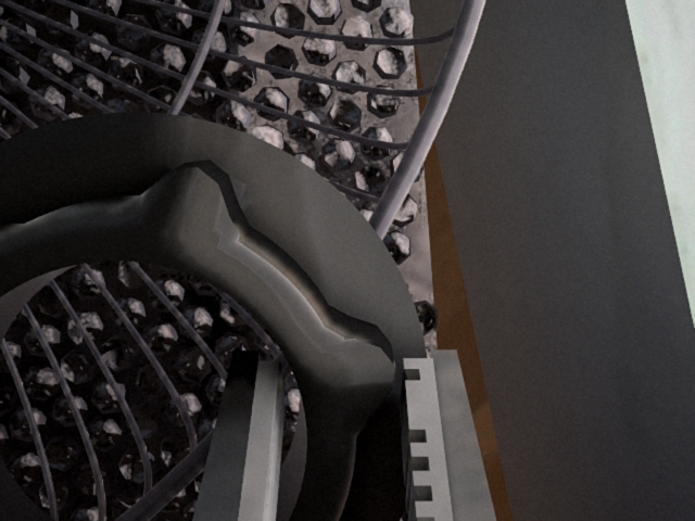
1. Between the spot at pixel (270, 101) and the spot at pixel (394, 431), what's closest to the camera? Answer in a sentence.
I'd say the spot at pixel (394, 431).
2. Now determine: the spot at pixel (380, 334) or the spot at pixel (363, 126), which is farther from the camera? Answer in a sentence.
The spot at pixel (363, 126) is farther.
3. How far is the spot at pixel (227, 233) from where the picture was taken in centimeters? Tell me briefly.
9.1 cm, roughly.
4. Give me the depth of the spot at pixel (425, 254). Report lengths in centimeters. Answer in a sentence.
It's 21.7 cm away.
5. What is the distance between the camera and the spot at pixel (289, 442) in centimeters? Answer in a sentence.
That's 20.8 cm.
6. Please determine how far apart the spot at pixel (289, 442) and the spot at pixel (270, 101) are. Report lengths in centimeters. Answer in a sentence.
That's roughly 9.7 cm.
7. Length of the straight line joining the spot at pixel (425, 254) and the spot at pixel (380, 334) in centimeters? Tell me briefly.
Roughly 11.4 cm in a straight line.
